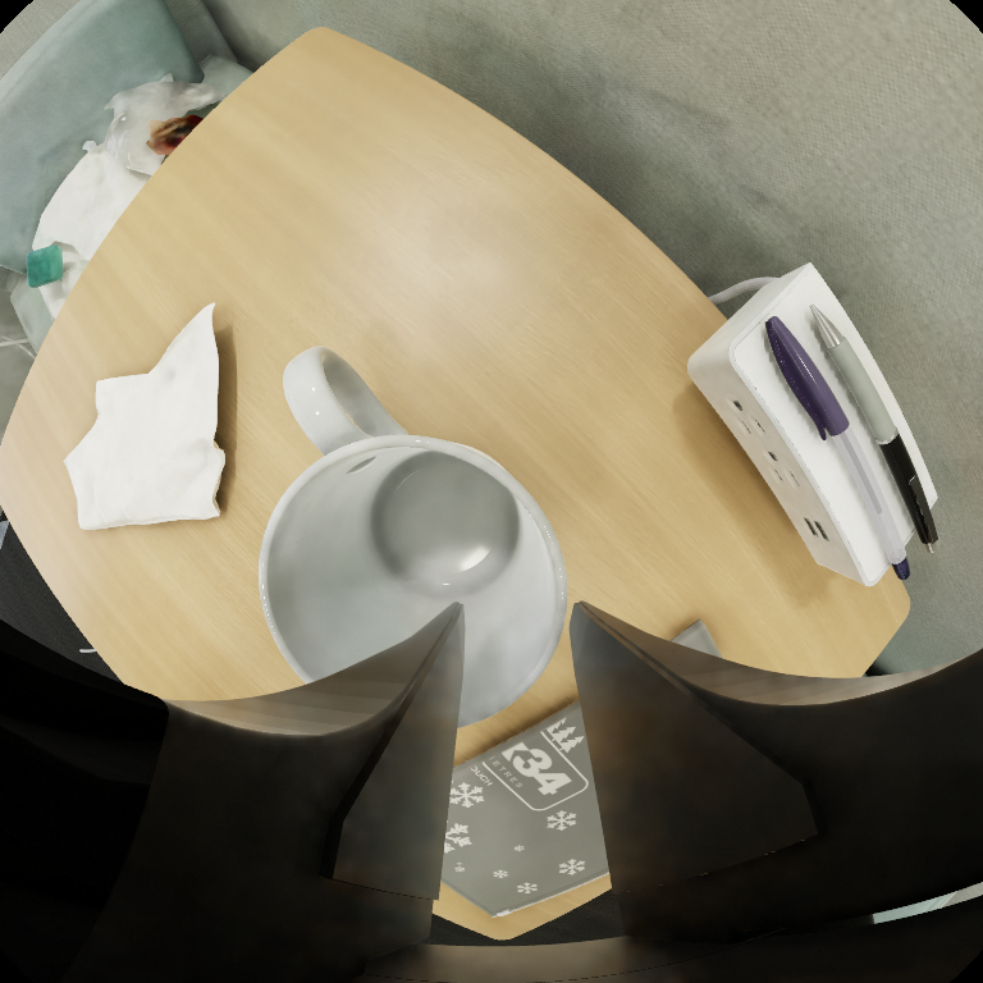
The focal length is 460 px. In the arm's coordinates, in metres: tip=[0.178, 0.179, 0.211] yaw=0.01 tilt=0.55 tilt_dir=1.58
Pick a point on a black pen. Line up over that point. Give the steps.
Black pen: at (909, 484)
Spot straight below the gripper: (504, 524)
Offset right in the image: about 0.181 m
Offset up in the image: about 0.030 m
Image right, in the arm's axes = (cos(yaw), sin(yaw)) = (cos(0.01), sin(0.01)) = (1.000, 0.010)
Image up, in the arm's axes = (-sin(yaw), cos(yaw)) = (-0.010, 1.000)
Move = offset right * image right + offset up * image up = 0.181 * (1.000, 0.010) + 0.030 * (-0.010, 1.000) = (0.181, 0.032) m
Goal = tip + move = (0.178, 0.179) + (0.181, 0.032) = (0.359, 0.211) m
Length of the move = sqrt(0.181^2 + 0.032^2) = 0.184 m
Already lined up (within 0.02 m)? 0.184 >= 0.02, so no
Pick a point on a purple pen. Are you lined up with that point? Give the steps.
Purple pen: at (833, 416)
Spot straight below the gripper: (504, 524)
Offset right in the image: about 0.129 m
Offset up in the image: about 0.057 m
Image right, in the arm's axes = (cos(yaw), sin(yaw)) = (cos(0.01), sin(0.01)) = (1.000, 0.010)
Image up, in the arm's axes = (-sin(yaw), cos(yaw)) = (-0.010, 1.000)
Move = offset right * image right + offset up * image up = 0.129 * (1.000, 0.010) + 0.057 * (-0.010, 1.000) = (0.128, 0.058) m
Goal = tip + move = (0.178, 0.179) + (0.128, 0.058) = (0.306, 0.237) m
Length of the move = sqrt(0.128^2 + 0.058^2) = 0.141 m
Lined up (within 0.02 m)? 0.141 >= 0.02, so no
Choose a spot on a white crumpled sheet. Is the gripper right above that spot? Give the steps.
White crumpled sheet: at (146, 433)
Spot straight below the gripper: (504, 524)
Offset right in the image: about -0.213 m
Offset up in the image: about 0.052 m
Image right, in the arm's axes = (cos(yaw), sin(yaw)) = (cos(0.01), sin(0.01)) = (1.000, 0.010)
Image up, in the arm's axes = (-sin(yaw), cos(yaw)) = (-0.010, 1.000)
Move = offset right * image right + offset up * image up = -0.213 * (1.000, 0.010) + 0.052 * (-0.010, 1.000) = (-0.214, 0.050) m
Goal = tip + move = (0.178, 0.179) + (-0.214, 0.050) = (-0.036, 0.229) m
Length of the move = sqrt((-0.214)^2 + 0.050^2) = 0.220 m
Lined up (within 0.02 m)? 0.220 >= 0.02, so no
